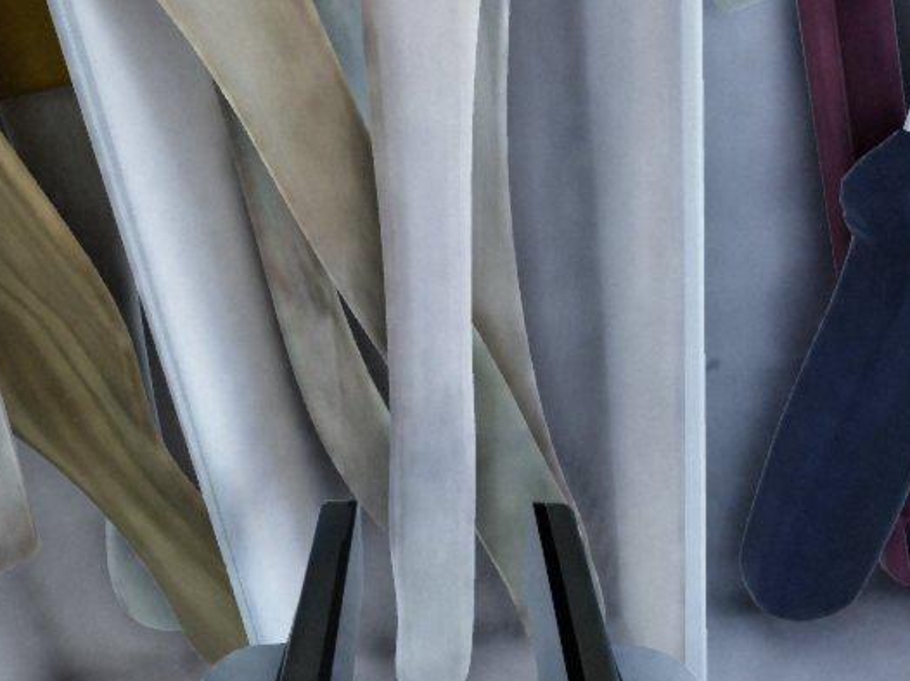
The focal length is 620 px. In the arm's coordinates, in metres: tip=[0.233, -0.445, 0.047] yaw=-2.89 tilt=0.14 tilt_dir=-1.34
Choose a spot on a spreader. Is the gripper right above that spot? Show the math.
Spreader: at (852, 453)
Where the gripper would land: (443, 487)
Offset right in the picture ~ 0.091 m
Offset up in the picture ~ 0.002 m
Picture right, in the arm's axes = (cos(yaw), sin(yaw)) = (cos(-2.89), sin(-2.89)) = (-0.969, -0.249)
Picture up, in the arm's axes = (-sin(yaw), cos(yaw)) = (0.249, -0.969)
Move = offset right * picture right + offset up * picture up = 0.091 * (-0.969, -0.249) + 0.002 * (0.249, -0.969) = (-0.088, -0.025) m
New position = tip + move = (0.233, -0.445) + (-0.088, -0.025) = (0.145, -0.470) m
Length of the move = sqrt((-0.088)**2 + (-0.025)**2) = 0.091 m
Lined up (within 0.02 m)? 0.091 >= 0.02, so no
